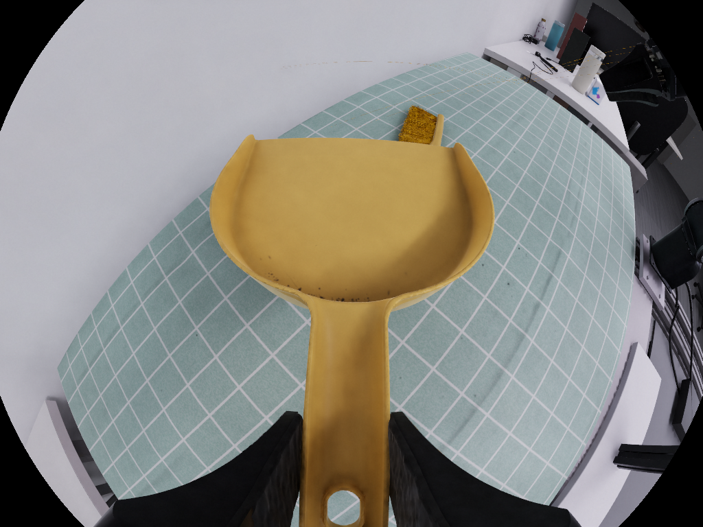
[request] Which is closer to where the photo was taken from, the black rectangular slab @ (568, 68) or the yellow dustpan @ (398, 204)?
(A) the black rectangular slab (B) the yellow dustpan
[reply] (B) the yellow dustpan
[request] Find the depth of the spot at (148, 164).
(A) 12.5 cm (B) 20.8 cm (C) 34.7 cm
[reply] (B) 20.8 cm
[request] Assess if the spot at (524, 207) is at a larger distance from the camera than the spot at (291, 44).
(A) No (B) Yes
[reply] (B) Yes
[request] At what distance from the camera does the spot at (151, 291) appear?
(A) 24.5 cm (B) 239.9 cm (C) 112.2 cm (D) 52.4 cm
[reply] (A) 24.5 cm
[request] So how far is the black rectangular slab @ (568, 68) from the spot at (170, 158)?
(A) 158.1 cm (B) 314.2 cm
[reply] (A) 158.1 cm
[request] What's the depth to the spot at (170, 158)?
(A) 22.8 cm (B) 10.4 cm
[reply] (A) 22.8 cm
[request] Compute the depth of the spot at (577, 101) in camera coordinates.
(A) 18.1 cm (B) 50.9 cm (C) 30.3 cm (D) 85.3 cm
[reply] (B) 50.9 cm
